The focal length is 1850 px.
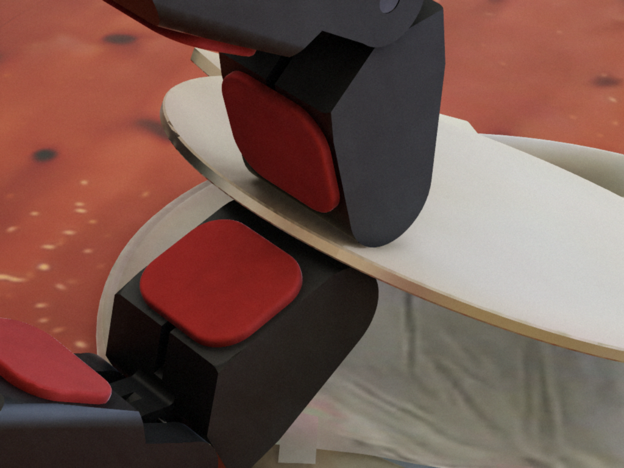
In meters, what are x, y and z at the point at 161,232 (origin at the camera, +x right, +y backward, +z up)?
(-0.044, -0.543, 0.000)

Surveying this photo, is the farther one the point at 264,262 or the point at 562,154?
the point at 562,154

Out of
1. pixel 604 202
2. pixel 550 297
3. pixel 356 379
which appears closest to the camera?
pixel 550 297

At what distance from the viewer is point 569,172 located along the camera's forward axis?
569 mm

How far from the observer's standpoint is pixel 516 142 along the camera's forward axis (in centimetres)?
61.0

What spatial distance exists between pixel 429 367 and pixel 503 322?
0.296ft

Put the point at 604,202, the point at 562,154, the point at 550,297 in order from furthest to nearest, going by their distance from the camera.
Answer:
the point at 562,154 > the point at 604,202 > the point at 550,297

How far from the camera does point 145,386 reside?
1.383ft

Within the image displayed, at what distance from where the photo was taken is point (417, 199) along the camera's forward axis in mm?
424

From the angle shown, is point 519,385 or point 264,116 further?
point 519,385

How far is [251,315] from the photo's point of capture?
40.9 cm

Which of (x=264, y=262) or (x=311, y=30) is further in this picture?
(x=264, y=262)

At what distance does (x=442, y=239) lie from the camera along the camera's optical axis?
1.472 feet

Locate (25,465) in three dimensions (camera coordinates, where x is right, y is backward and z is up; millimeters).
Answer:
(-58, -372, -46)

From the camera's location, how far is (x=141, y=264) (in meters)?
0.53

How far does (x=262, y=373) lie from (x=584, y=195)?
0.547 ft

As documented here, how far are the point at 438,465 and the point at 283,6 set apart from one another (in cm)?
14.3

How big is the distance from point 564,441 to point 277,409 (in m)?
0.09

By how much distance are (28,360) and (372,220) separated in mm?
85

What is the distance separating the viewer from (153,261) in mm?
426

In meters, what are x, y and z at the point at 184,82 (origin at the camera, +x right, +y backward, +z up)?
(-0.035, -0.505, 0.041)

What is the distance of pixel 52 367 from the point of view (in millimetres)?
386

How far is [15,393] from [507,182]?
20.2 cm
